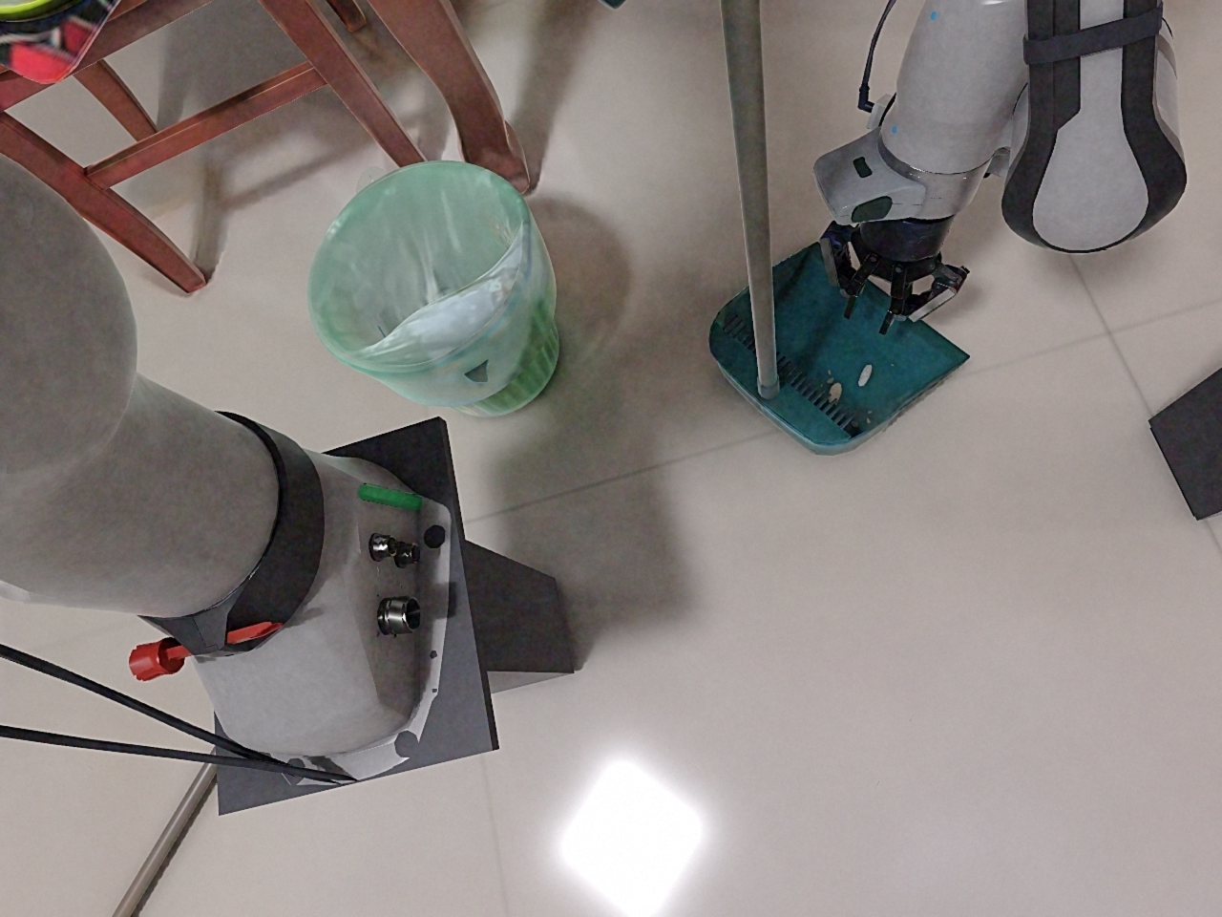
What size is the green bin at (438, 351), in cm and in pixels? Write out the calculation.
Actual size ≈ 29.1 cm
Opposite edges: (334, 220), (559, 346)
Apparent size = sqrt((559 - 334)^2 + (346 - 220)^2) = 258 px
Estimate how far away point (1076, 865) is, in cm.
70.2
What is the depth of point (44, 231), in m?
0.198
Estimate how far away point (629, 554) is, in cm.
88.2
